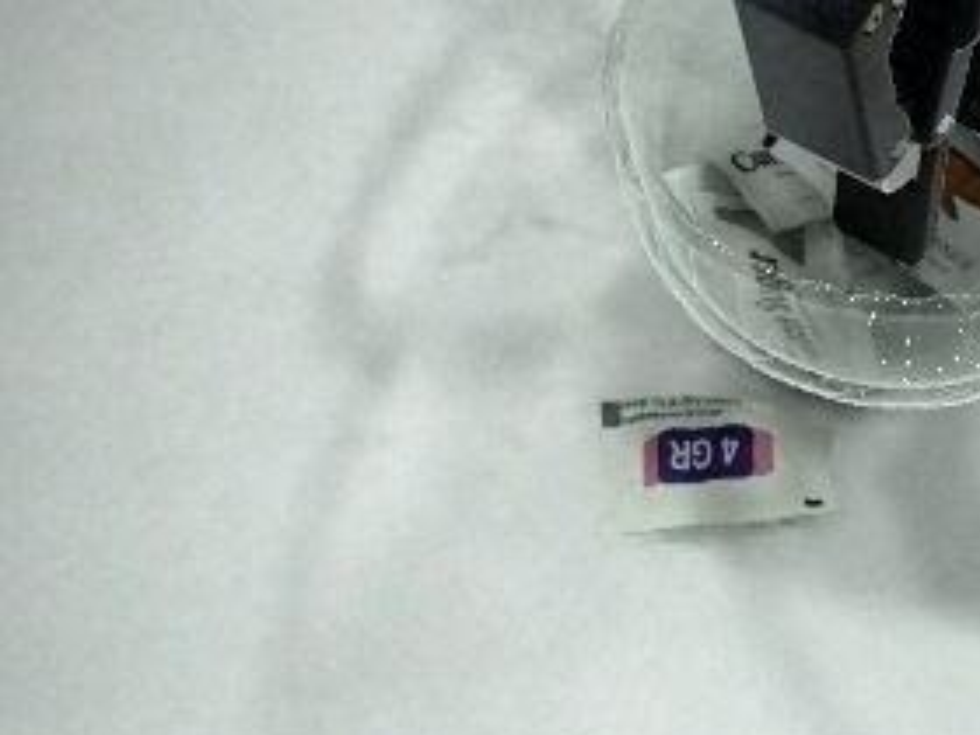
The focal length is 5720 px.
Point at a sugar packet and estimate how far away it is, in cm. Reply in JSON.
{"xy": [771, 481], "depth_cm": 115.0}
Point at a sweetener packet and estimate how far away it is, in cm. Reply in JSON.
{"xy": [764, 169], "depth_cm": 118.3}
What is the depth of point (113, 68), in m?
1.224
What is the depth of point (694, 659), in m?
1.127
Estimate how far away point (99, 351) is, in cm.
117.2
